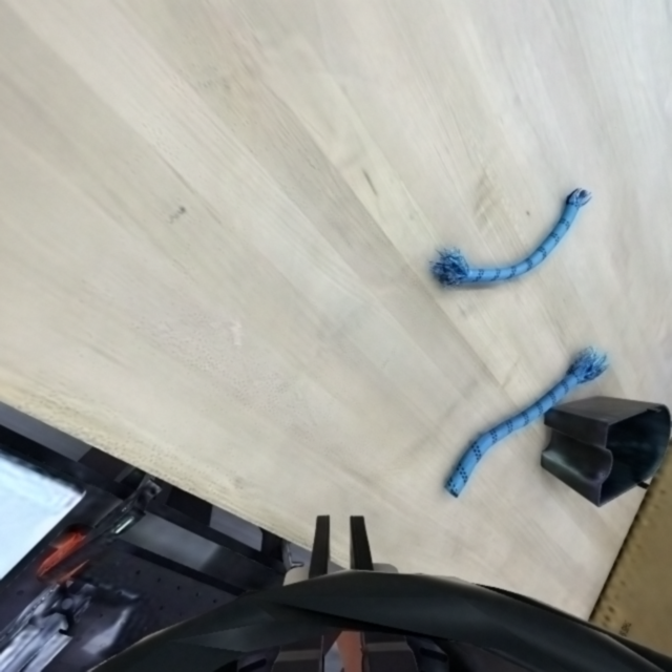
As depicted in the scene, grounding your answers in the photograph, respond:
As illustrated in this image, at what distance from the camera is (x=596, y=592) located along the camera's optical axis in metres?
0.418

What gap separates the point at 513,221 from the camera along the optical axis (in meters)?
0.250

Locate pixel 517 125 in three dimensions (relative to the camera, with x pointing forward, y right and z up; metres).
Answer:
(0.239, 0.181, 0.211)

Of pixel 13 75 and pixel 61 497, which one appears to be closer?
pixel 13 75

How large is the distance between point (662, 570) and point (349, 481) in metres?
0.624

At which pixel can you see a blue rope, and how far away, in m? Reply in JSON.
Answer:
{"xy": [452, 271], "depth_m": 0.202}

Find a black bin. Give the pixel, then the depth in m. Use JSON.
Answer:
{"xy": [618, 434], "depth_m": 0.349}

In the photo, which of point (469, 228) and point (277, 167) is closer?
point (277, 167)

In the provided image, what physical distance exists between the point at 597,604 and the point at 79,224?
84.8cm

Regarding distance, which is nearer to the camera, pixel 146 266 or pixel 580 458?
pixel 146 266

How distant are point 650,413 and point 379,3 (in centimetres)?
54.2

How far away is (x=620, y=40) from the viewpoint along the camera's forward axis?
289 millimetres

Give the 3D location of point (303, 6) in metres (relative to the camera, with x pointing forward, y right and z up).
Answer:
(0.156, -0.021, 0.216)

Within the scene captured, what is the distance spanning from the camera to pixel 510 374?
27.2 cm

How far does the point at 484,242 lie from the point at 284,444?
26.3 cm

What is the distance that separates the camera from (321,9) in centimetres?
16.1

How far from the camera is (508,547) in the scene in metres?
0.304

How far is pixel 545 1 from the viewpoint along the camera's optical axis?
23.7cm

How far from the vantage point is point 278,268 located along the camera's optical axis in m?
0.166
